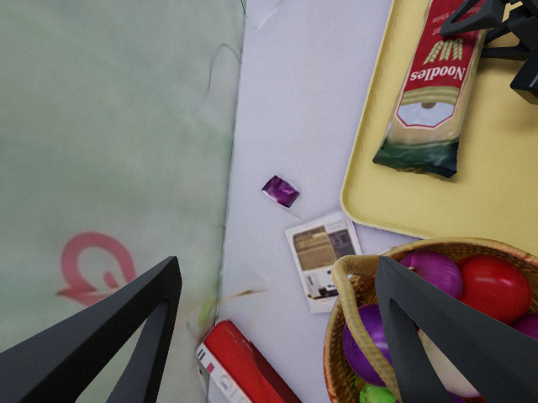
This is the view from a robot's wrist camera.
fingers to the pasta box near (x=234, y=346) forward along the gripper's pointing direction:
0.197 m
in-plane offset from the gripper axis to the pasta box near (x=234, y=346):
left: 0.057 m and down: 0.329 m
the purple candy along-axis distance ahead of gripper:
0.357 m
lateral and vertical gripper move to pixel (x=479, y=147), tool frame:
right: 0.257 m and down: 0.064 m
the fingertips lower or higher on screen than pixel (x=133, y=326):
higher
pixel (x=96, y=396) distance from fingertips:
0.337 m
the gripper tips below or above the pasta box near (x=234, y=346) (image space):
above
